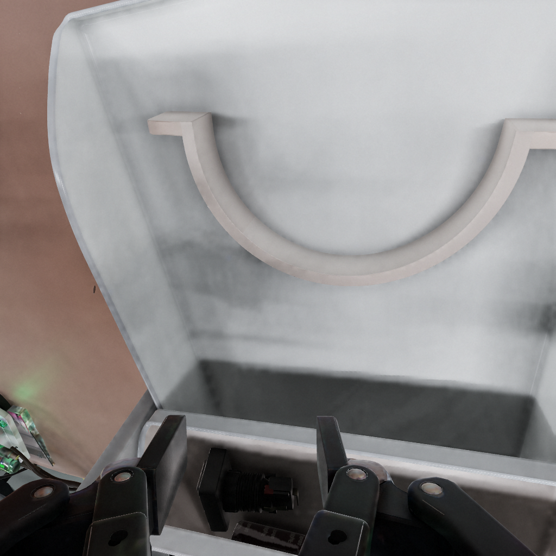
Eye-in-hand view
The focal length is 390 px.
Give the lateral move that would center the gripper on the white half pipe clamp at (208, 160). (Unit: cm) Left 3.1 centimetres.
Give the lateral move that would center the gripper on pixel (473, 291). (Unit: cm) Right 12.3 centimetres.
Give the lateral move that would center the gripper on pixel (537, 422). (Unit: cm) Right 17.5 centimetres.
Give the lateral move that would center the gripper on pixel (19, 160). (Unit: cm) Left 26.2 centimetres.
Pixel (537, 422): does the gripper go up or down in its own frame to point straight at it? Down.
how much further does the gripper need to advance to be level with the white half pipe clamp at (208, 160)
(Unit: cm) 7.4 centimetres.
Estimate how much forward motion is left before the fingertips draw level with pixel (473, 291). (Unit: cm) 8.6 centimetres.
